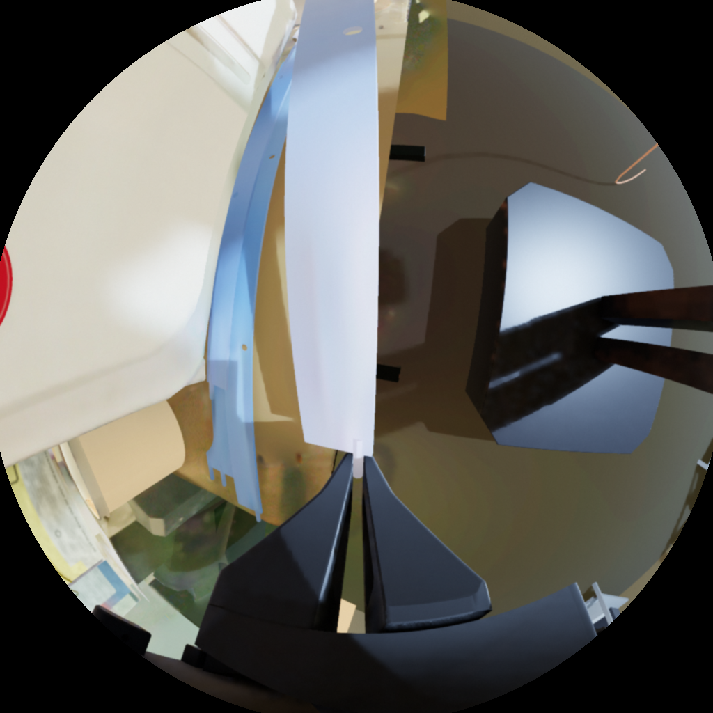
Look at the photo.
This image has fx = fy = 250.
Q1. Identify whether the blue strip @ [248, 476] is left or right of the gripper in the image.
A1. Should be left.

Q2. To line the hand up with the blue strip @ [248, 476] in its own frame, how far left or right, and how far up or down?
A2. The gripper should go 10.1 cm left and 9.3 cm down.

